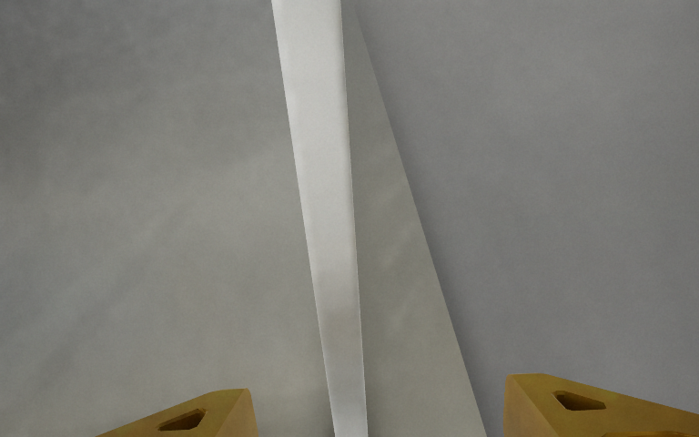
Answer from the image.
Operator: Depth of pixel x=648, y=45 minus depth of pixel x=444, y=423?
A. 30.0 inches
B. 3.3 inches
C. 6.9 inches
D. 14.4 inches
Robot: C. 6.9 inches
Operator: How much deeper does pixel x=641, y=15 sit in the image than pixel x=29, y=123?
A. 3.2 inches
B. 6.9 inches
C. 1.5 inches
Robot: A. 3.2 inches
Operator: Report the point-to-point distance between pixel x=191, y=382 and pixel x=648, y=45.
A. 11.8 inches
B. 8.2 inches
Robot: A. 11.8 inches
Operator: Tell me the distance from the camera to pixel x=191, y=382.
A. 3.1 inches
B. 6.3 inches
C. 12.9 inches
D. 26.1 inches
Robot: B. 6.3 inches
Operator: does pixel x=173, y=289 sit closer to the lens than pixel x=491, y=117 does
A. Yes
B. No
Robot: A. Yes
